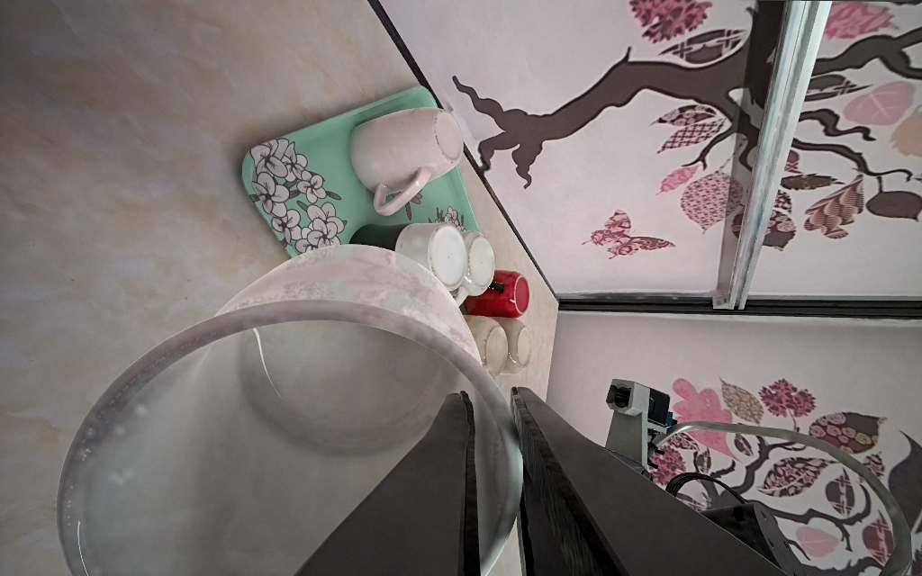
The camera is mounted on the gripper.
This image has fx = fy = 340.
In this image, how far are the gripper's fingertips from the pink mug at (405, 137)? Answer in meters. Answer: Roughly 0.303 m.
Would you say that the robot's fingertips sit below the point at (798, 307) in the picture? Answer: Yes.
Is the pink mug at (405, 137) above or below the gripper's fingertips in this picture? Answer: Above.
